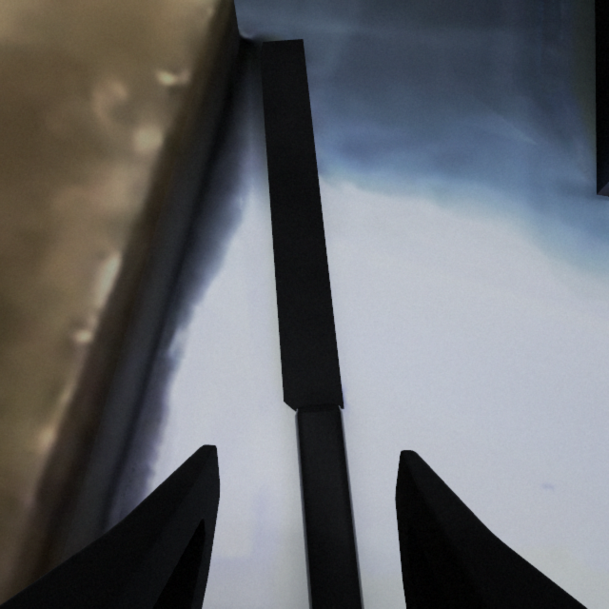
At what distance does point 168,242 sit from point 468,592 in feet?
0.566

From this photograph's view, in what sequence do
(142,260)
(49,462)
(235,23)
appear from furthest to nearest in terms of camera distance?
(235,23), (142,260), (49,462)

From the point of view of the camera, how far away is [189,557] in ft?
0.308

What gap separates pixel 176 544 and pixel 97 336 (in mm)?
111

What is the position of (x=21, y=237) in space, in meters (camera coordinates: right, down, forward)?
(-0.106, -0.025, 0.188)

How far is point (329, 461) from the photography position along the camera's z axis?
0.185 m

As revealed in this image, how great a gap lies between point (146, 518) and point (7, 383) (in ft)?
0.394

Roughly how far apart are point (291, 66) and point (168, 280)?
13.8cm

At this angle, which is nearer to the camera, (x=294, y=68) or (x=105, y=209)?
(x=105, y=209)

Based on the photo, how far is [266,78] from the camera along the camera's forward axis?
0.859ft

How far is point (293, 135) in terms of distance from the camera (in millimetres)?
249

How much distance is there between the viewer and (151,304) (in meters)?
0.195

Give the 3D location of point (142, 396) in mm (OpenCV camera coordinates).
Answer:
(-64, 36, 198)

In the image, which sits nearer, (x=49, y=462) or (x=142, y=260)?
(x=49, y=462)

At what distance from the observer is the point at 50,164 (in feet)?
0.654

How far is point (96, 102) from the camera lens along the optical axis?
21.0 cm

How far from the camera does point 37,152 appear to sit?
0.201 m
